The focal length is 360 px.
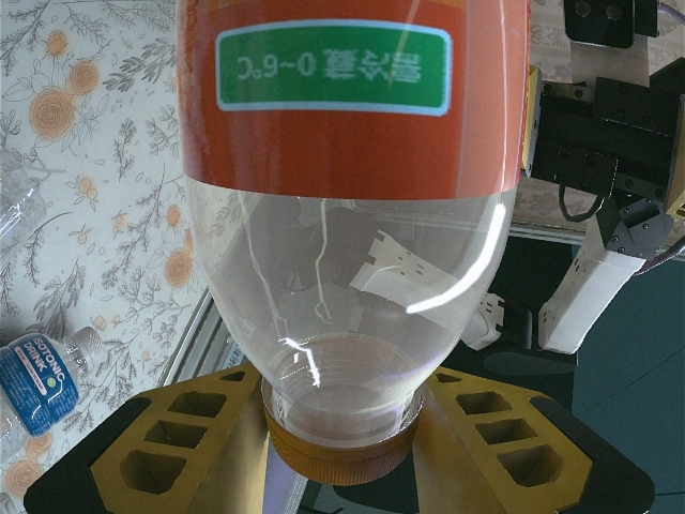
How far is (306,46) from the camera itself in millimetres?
29

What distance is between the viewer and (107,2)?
0.644 ft

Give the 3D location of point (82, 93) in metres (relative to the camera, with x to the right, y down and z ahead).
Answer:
(-0.204, -0.128, 0.206)

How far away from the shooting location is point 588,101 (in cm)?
15.8

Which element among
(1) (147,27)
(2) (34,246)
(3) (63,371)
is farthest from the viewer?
(1) (147,27)

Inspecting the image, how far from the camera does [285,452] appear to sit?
7.4 cm

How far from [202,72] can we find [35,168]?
0.841 feet

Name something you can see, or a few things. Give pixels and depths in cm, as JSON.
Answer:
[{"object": "plastic bottle", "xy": [351, 117], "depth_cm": 3.2}]

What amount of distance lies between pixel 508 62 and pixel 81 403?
1.150 feet

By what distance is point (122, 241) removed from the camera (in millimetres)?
272

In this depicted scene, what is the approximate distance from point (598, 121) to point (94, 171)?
355 mm

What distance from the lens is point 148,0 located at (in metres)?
0.23

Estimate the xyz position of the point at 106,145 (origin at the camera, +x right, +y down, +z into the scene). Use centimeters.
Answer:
(-19.6, -9.3, 24.0)

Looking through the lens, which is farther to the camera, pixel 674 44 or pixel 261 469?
pixel 674 44

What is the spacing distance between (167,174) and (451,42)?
0.34 meters

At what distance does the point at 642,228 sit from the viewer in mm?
212

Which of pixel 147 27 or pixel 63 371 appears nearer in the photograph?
pixel 63 371

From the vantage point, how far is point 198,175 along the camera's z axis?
42 mm
